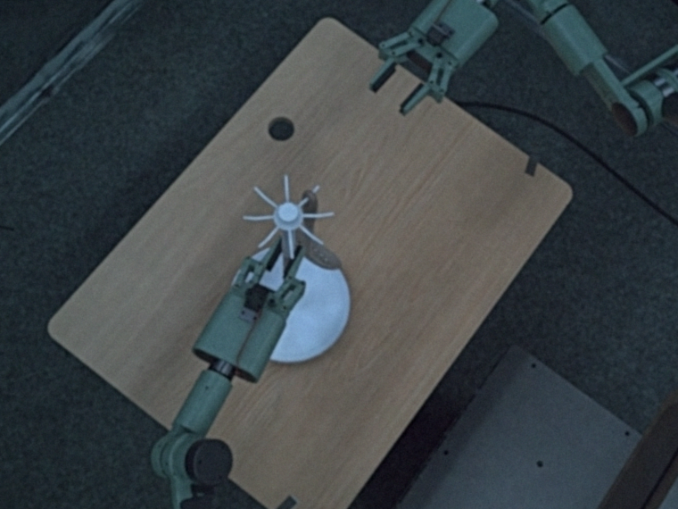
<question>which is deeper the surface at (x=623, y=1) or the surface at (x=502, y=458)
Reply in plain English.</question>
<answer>Of the surface at (x=623, y=1) and the surface at (x=502, y=458), the one sitting further away is the surface at (x=623, y=1).</answer>
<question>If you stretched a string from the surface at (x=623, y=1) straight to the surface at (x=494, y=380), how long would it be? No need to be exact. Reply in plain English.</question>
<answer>A straight line from the surface at (x=623, y=1) to the surface at (x=494, y=380) would be 129 centimeters long.</answer>
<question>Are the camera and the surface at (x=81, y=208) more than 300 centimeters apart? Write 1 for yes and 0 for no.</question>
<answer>0</answer>
